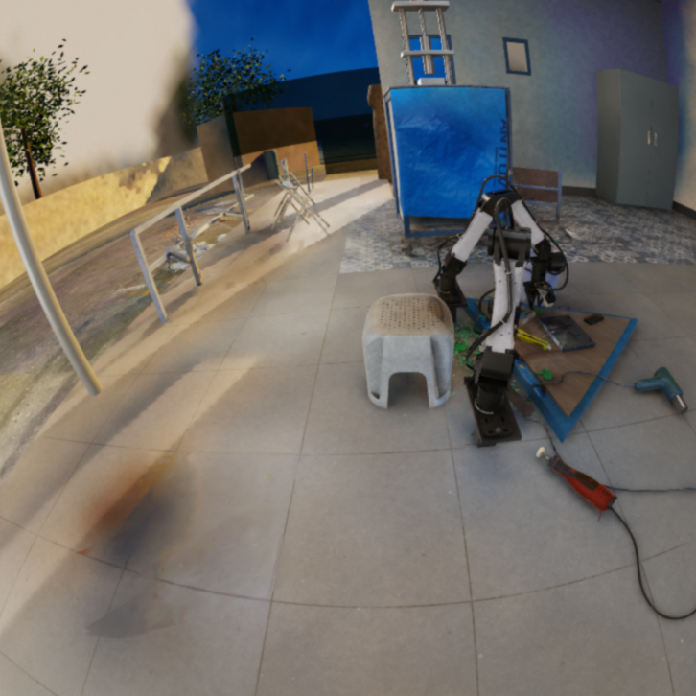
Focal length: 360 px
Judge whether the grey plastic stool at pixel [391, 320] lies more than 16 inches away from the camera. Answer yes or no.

Yes

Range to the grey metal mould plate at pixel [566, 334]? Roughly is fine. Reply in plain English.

About 43 inches.

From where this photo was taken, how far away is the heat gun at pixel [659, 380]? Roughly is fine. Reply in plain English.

The camera is 34 inches from the heat gun at pixel [659, 380].

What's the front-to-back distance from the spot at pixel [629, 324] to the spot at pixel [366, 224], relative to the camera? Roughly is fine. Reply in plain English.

The spot at pixel [366, 224] sits 62 inches further back.

